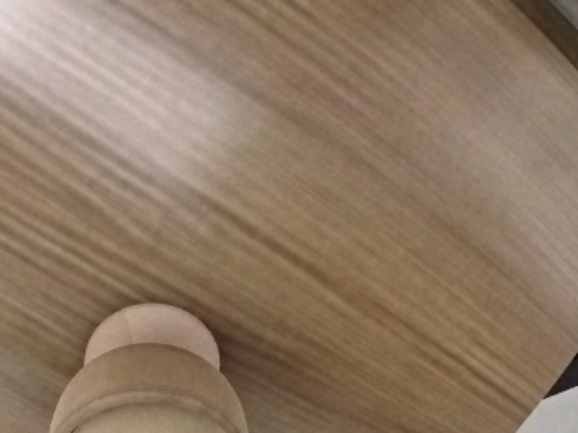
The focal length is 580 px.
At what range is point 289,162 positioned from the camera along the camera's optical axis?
167mm

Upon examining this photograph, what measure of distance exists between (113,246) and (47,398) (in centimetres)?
5.7

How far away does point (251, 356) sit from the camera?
0.178 m

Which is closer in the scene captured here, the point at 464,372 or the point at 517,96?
the point at 517,96

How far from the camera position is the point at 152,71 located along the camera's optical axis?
15.2 cm

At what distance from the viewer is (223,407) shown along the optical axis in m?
0.121

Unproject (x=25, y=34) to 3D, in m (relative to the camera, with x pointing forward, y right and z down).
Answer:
(0.141, -0.071, -0.051)

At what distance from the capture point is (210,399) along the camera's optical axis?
0.120m

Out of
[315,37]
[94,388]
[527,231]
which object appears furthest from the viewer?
[527,231]

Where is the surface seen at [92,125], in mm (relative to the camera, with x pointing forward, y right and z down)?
(152, -54, -26)

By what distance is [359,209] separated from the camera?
6.88 inches

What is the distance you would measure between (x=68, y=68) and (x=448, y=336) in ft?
0.487

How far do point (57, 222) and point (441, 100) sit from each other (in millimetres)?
120

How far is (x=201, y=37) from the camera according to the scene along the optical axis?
15.3 cm

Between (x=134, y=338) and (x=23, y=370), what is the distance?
41 millimetres

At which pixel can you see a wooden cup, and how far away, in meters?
[146,340], 0.158 meters

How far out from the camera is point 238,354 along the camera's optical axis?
0.177m

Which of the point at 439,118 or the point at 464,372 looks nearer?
the point at 439,118
